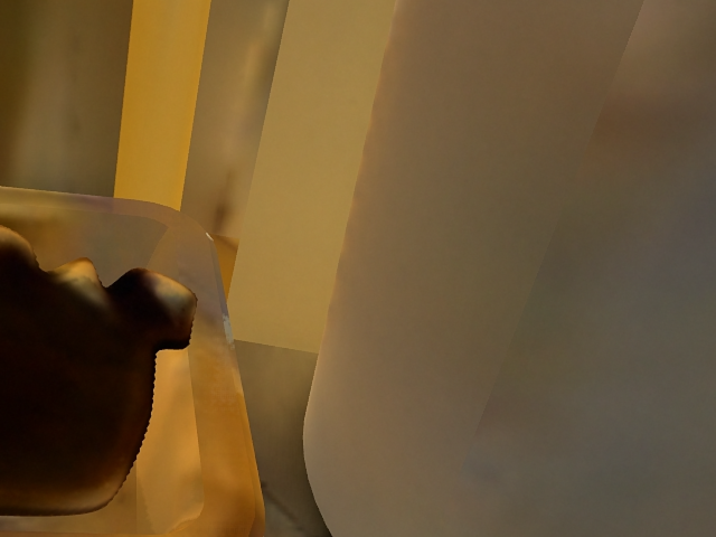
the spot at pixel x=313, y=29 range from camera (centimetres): 18.9
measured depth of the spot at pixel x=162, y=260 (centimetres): 16.9
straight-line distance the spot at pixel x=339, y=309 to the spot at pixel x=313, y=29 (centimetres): 7.3
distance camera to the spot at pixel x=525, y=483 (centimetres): 11.5
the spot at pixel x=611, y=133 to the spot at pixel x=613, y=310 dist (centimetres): 2.1
